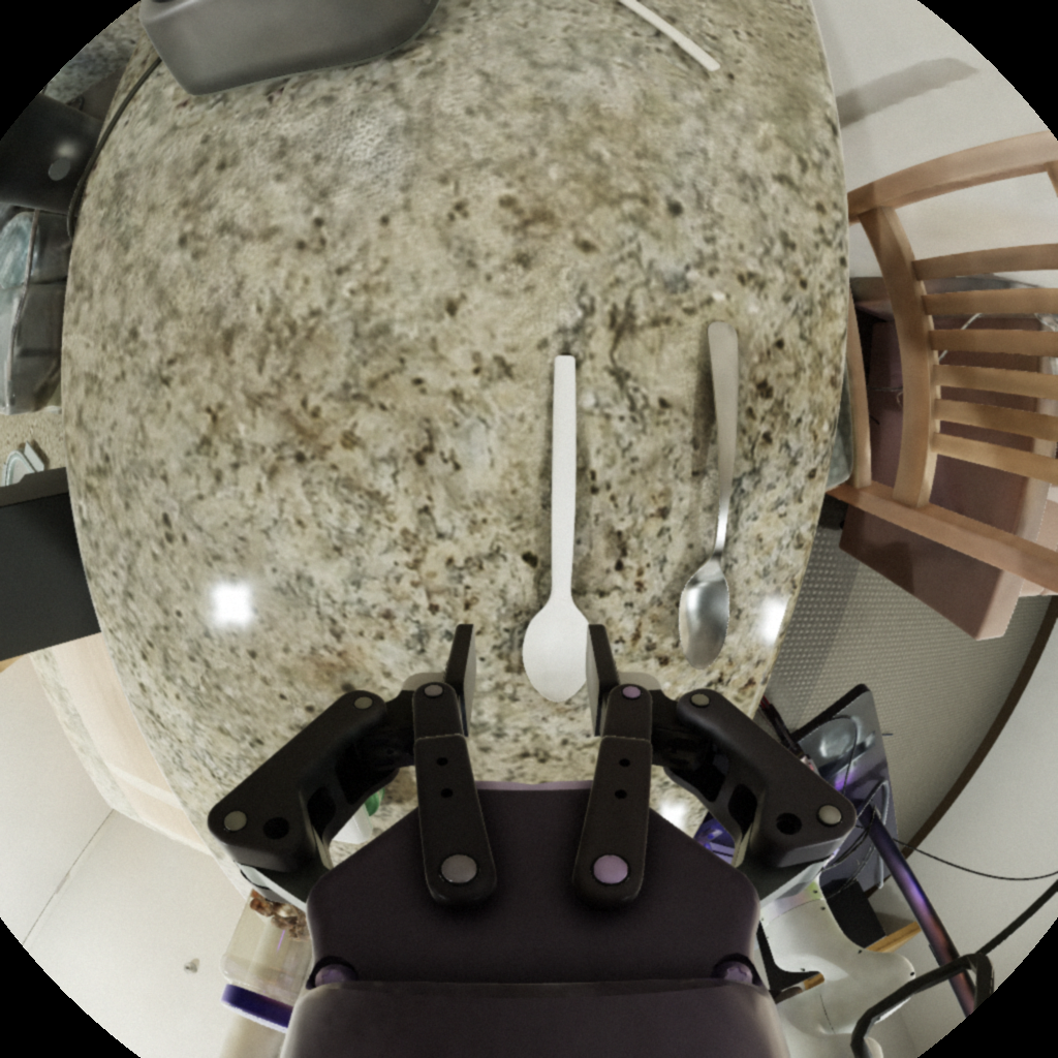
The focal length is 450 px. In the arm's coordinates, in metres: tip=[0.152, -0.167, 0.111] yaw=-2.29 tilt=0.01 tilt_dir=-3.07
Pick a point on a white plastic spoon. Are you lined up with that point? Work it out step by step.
White plastic spoon: pixel (545, 638)
Spot straight below the gripper: (530, 575)
Error right in the picture ≈ 0.007 m
Error up in the picture ≈ -0.034 m
Picture right, in the arm's axes = (cos(yaw), sin(yaw)) = (cos(-2.29), sin(-2.29)) = (-0.659, -0.752)
Picture up, in the arm's axes = (-sin(yaw), cos(yaw)) = (0.752, -0.659)
Move = error right × picture right + error up × picture up = 0.007 × (-0.659, -0.752) + (-0.034) × (0.752, -0.659) = (-0.030, 0.017) m
Goal = tip + move = (0.152, -0.167) + (-0.030, 0.017) = (0.122, -0.150) m
Length of the move = √((-0.030)² + 0.017²) = 0.034 m
Lined up (within 0.02 m)? 0.034 ≥ 0.02, so no
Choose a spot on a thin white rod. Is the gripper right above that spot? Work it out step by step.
Thin white rod: pixel (708, 64)
Spot straight below the gripper: (530, 575)
Error right in the picture ≈ 0.094 m
Error up in the picture ≈ 0.281 m
Picture right, in the arm's axes = (cos(yaw), sin(yaw)) = (cos(-2.29), sin(-2.29)) = (-0.659, -0.752)
Picture up, in the arm's axes = (-sin(yaw), cos(yaw)) = (0.752, -0.659)
Move = error right × picture right + error up × picture up = 0.094 × (-0.659, -0.752) + 0.281 × (0.752, -0.659) = (0.149, -0.256) m
Goal = tip + move = (0.152, -0.167) + (0.149, -0.256) = (0.301, -0.423) m
Length of the move = √(0.149² + (-0.256)²) = 0.296 m
Lined up (within 0.02 m)? 0.296 ≥ 0.02, so no
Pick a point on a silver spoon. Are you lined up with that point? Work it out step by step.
Silver spoon: pixel (708, 608)
Spot straight below the gripper: (530, 575)
Error right in the picture ≈ 0.095 m
Error up in the picture ≈ -0.020 m
Picture right, in the arm's axes = (cos(yaw), sin(yaw)) = (cos(-2.29), sin(-2.29)) = (-0.659, -0.752)
Picture up, in the arm's axes = (-sin(yaw), cos(yaw)) = (0.752, -0.659)
Move = error right × picture right + error up × picture up = 0.095 × (-0.659, -0.752) + (-0.020) × (0.752, -0.659) = (-0.078, -0.058) m
Goal = tip + move = (0.152, -0.167) + (-0.078, -0.058) = (0.074, -0.225) m
Length of the move = √((-0.078)² + (-0.058)²) = 0.097 m
Lined up (within 0.02 m)? 0.097 ≥ 0.02, so no
